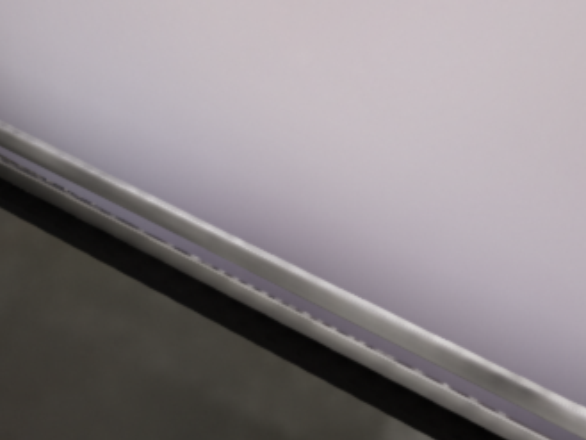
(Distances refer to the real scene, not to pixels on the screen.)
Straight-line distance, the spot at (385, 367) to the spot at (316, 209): 7.4 cm.
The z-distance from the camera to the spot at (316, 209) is 34.6 cm.
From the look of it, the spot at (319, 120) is 32.3 cm from the camera.
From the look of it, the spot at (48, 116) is 39.6 cm from the camera.
